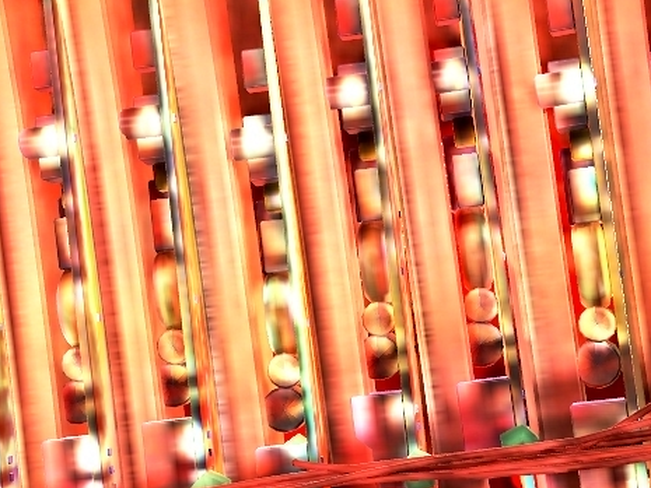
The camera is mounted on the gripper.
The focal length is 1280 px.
(1) How far off is the point at (149, 172) from whoever took this picture? A rough figure will do.
Solution: Depth: 0.23 meters.
(2) The point at (219, 333) — depth? A rough figure will do.
Solution: The point at (219, 333) sits about 0.21 meters away.
(3) what is distance of the point at (563, 252) to the camera
A rough figure will do.
Solution: Roughly 0.21 meters.
(4) Looking at this photo, what's the depth of the point at (293, 169)? A rough figure will do.
Solution: It's roughly 0.21 meters from the lens.
(5) Estimate the camera's range to the point at (199, 374). A rough figure will do.
Solution: The depth is 0.21 meters.
(6) Tell me the distance between the camera and the point at (501, 67). A rough figure will do.
Solution: Estimated at 0.21 meters.
(7) What's the z-distance of the point at (417, 59) from the camera? A rough figure will do.
Solution: 0.21 meters or so.
